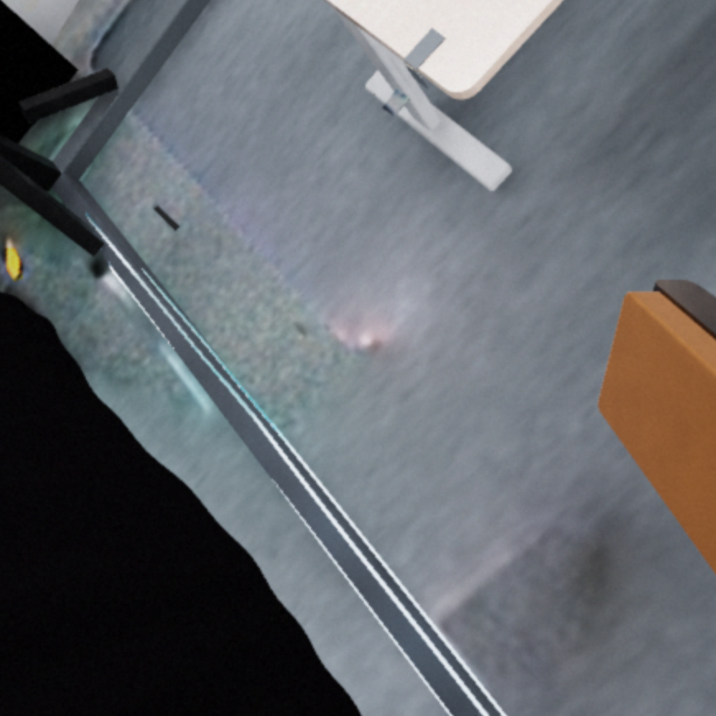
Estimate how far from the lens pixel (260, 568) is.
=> 1.40 m
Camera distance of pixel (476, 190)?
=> 1.33 m
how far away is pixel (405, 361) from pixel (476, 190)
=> 0.35 m
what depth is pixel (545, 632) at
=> 1.18 m
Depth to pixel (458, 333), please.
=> 1.31 m
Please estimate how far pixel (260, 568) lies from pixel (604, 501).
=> 0.67 m
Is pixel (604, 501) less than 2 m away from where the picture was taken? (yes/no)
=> Yes
